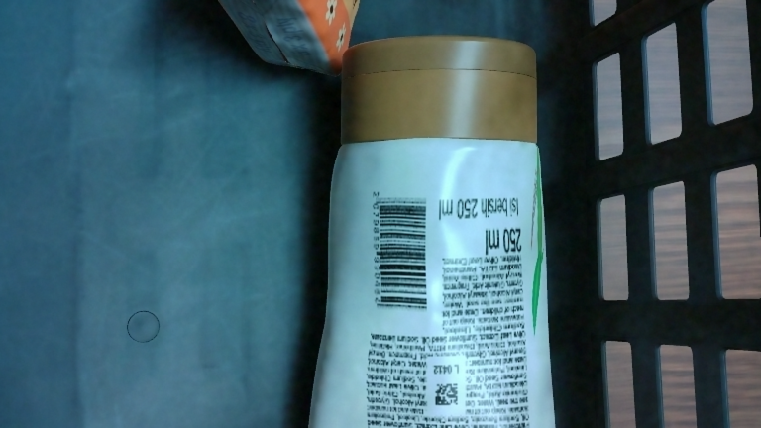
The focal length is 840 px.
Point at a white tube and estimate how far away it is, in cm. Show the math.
Pixel: (472, 293)
Opposite edges: (328, 231), (544, 231)
Size in the image = 544 - 328 = 216 px
Actual size ≈ 5.1 cm
Distance from the camera = focal length · actual size / size in the image = 840 · 5.1 / 216 = 19.8 cm
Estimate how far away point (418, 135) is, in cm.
18.0
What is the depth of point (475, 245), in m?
0.182
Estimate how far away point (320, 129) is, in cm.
22.7
